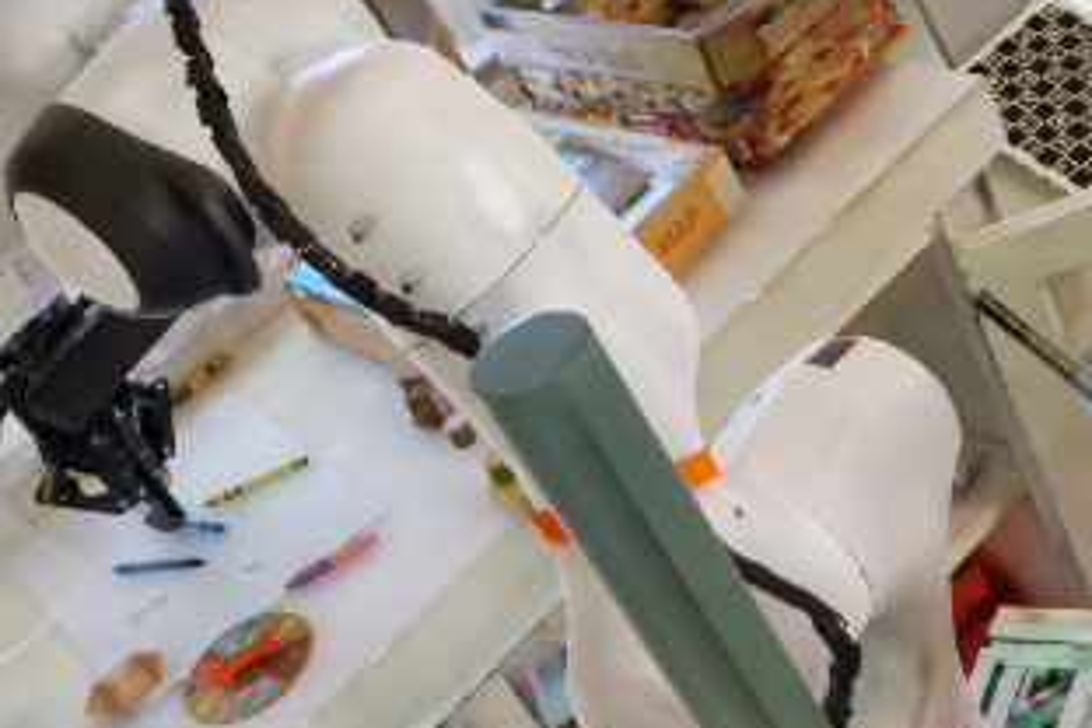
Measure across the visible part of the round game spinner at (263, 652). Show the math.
Physical size ≈ 9.6 cm
Opposite edges: (196, 720), (300, 616)
Apparent size = √((300 - 196)² + (720 - 616)²) = 147 px
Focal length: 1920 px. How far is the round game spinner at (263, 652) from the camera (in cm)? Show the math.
Distance = focal length · physical size / apparent size = 1920 · 9.6 / 147 = 125.4 cm
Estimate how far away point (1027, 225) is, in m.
1.49
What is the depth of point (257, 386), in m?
1.54
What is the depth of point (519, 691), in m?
1.60
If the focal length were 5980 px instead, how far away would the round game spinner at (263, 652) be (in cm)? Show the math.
Distance = focal length · physical size / apparent size = 5980 · 9.6 / 147 = 390.5 cm
